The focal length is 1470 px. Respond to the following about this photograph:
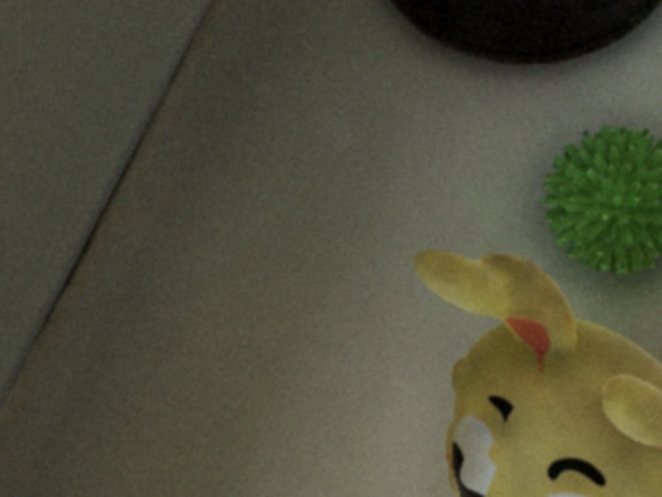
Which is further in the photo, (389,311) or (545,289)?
(389,311)

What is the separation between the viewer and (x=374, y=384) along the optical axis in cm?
39.9

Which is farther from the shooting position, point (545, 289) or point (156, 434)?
point (156, 434)

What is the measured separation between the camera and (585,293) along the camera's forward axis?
40.2 cm

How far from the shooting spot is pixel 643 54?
0.428m

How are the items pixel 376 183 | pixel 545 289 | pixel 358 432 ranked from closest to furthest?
pixel 545 289, pixel 358 432, pixel 376 183

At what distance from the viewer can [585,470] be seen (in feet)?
0.934

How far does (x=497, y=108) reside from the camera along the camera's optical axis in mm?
426

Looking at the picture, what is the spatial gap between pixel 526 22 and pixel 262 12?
80 millimetres

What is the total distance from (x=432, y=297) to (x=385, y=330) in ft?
0.052

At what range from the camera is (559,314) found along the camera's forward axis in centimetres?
28.2

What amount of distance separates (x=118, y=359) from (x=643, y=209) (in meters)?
0.149

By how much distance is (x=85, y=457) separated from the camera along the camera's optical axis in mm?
400

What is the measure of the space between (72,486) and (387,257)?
107 millimetres

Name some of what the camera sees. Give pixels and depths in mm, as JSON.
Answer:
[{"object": "toy rabbit", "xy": [636, 455], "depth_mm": 285}, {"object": "green spiky ball", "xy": [595, 209], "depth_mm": 376}]

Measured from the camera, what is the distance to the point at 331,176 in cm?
42.4

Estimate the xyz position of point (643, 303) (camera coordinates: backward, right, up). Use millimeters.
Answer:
(-399, 85, -15)

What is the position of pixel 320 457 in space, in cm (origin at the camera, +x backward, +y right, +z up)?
(-39.3, -0.3, -5.6)
